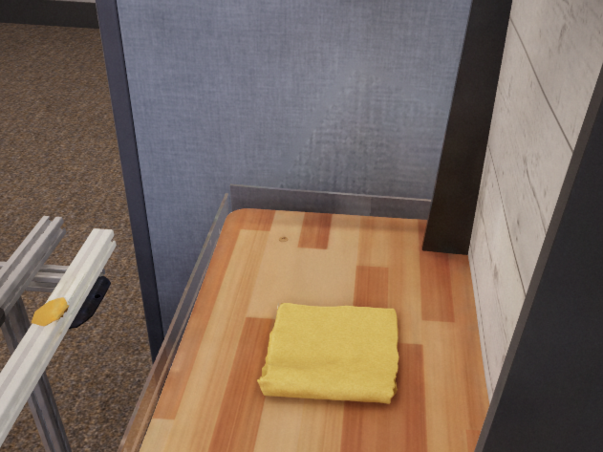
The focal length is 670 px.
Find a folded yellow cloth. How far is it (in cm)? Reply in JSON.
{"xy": [316, 360], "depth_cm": 51.6}
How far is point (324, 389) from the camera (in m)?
0.49
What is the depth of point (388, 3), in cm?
61.8
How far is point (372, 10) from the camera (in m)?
0.62
